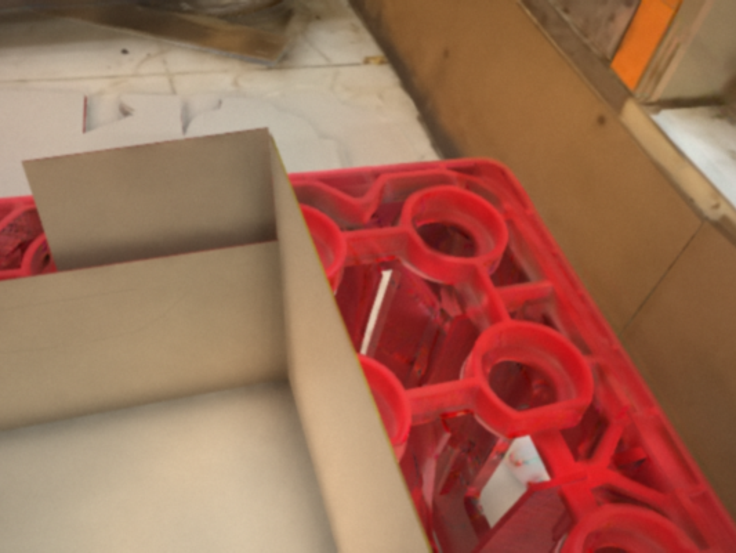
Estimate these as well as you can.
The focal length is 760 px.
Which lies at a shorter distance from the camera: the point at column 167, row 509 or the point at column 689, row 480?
The point at column 167, row 509
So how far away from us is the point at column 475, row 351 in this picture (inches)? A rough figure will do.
Approximately 10 inches
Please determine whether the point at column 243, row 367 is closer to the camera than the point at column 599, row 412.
Yep
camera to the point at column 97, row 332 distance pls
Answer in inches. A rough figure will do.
Approximately 7 inches
